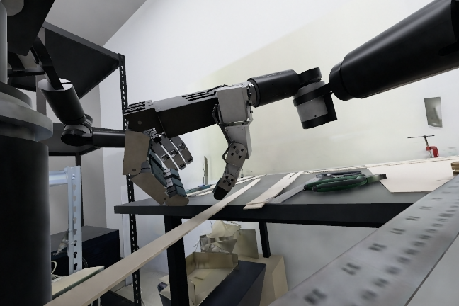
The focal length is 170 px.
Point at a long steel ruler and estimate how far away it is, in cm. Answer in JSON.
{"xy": [368, 262], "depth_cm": 8.3}
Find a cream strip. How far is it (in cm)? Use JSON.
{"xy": [76, 294], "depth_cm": 9.3}
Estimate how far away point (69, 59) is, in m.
1.16
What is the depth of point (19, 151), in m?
0.15
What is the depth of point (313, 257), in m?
0.95
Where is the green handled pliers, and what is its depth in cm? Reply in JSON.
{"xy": [360, 180], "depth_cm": 29.5}
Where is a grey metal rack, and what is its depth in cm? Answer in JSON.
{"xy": [73, 178], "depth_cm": 60.0}
